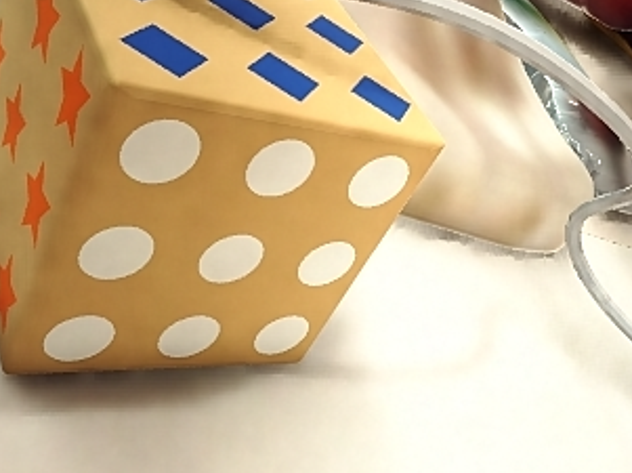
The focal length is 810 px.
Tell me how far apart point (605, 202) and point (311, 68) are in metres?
0.100

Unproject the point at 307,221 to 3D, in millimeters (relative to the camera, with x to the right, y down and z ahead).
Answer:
(-1, -2, 134)

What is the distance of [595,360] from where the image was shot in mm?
221

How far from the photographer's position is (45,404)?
5.22 inches

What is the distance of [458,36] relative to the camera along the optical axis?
0.239m

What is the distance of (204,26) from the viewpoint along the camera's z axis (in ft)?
0.407

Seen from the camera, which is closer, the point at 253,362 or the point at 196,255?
the point at 196,255

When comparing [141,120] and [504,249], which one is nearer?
[141,120]

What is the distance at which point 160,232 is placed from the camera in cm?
12.3

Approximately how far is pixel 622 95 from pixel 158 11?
392 mm

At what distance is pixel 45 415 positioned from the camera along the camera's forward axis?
0.131m

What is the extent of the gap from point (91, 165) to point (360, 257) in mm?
55

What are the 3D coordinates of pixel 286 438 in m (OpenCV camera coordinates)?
(-0.005, 0.037, 0.150)

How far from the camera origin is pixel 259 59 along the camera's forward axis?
124mm

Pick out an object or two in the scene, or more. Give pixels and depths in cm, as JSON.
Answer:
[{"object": "patterned toy cube", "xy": [263, 137], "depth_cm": 11.7}]

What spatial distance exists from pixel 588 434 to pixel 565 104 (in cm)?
14.7

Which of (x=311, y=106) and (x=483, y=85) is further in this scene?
(x=483, y=85)

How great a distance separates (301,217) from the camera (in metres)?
0.133
